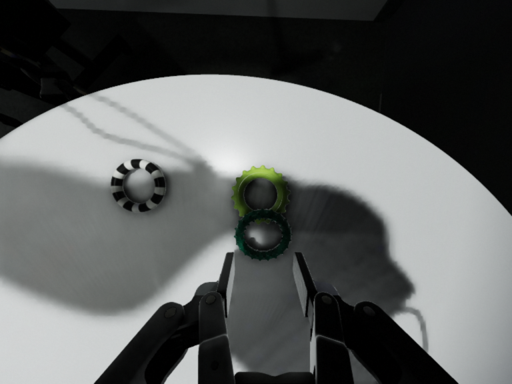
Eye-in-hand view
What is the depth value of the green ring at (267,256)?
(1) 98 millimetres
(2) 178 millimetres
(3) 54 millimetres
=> 2
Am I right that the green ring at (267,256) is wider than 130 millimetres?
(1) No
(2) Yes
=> 1
